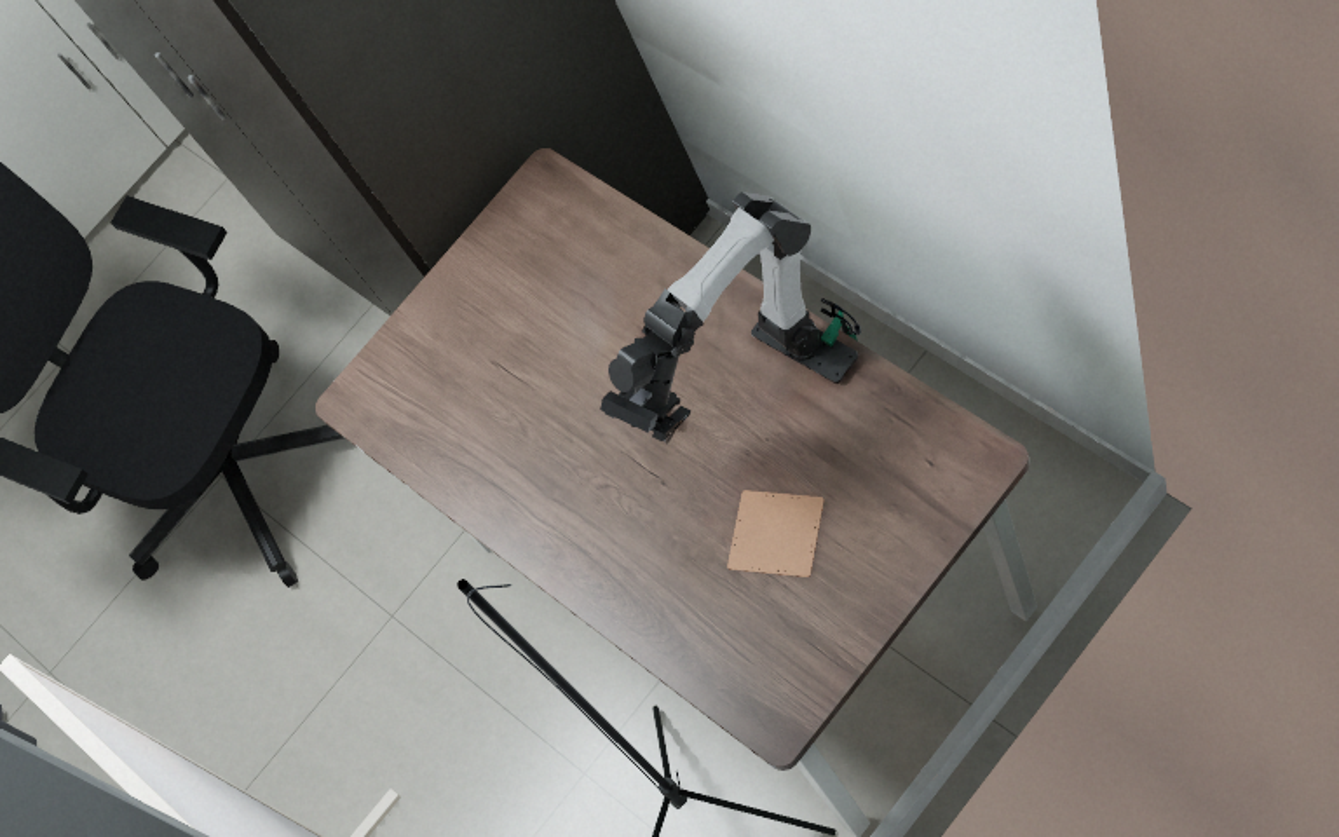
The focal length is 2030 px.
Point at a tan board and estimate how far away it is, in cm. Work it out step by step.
Location: (768, 523)
Edges: (734, 528), (817, 538)
Span in pixels = √((817 - 734)² + (538 - 528)²) = 84 px
True span ≈ 15.1 cm
Depth = focal length · true span / span in pixels = 2030 · 15.1 / 84 = 364.9 cm
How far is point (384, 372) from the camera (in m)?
3.88
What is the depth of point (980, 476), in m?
3.48
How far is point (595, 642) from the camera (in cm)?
435.9
